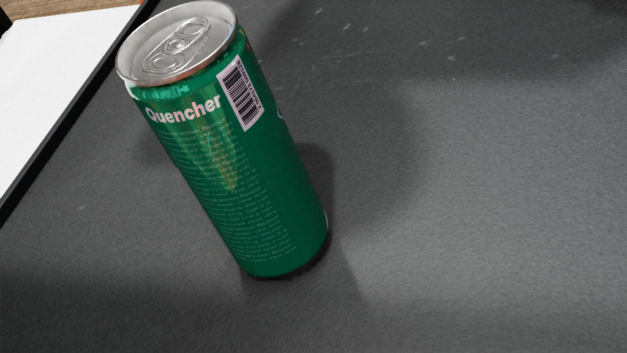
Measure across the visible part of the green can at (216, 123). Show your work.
True size ≈ 13.6 cm
Edge pixels: (161, 12), (293, 276)
Size in the image = √((293 - 161)² + (276 - 12)²) = 295 px
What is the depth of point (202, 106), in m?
0.28
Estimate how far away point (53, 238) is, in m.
0.43
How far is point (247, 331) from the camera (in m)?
0.34
